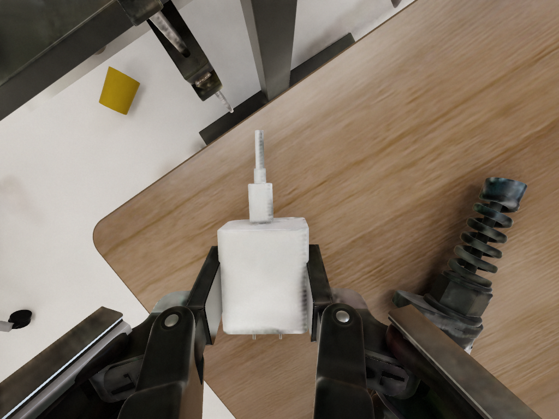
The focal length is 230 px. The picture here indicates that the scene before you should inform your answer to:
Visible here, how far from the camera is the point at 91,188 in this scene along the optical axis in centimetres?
86.2

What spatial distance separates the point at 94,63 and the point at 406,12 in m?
1.036

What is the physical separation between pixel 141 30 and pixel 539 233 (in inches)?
42.47

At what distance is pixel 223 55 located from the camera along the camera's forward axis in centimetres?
78.7

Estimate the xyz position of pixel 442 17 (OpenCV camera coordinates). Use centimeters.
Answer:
(9.6, -11.3, 13.7)

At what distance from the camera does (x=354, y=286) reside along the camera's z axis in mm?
165

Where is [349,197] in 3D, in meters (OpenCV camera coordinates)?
(0.047, -0.008, 0.154)

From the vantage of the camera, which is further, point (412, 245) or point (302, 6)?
point (302, 6)

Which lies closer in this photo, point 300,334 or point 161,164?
point 300,334

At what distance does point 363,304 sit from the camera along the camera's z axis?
8.1 centimetres

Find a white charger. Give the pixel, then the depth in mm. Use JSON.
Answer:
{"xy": [256, 295], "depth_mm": 100}

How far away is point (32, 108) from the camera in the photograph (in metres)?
0.816

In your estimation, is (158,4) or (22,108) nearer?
(158,4)

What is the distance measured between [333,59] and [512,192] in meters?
0.126

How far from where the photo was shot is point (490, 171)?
0.152 m

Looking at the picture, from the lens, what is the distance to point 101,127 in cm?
82.6

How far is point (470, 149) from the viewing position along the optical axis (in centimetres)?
14.9

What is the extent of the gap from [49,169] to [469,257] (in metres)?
1.202
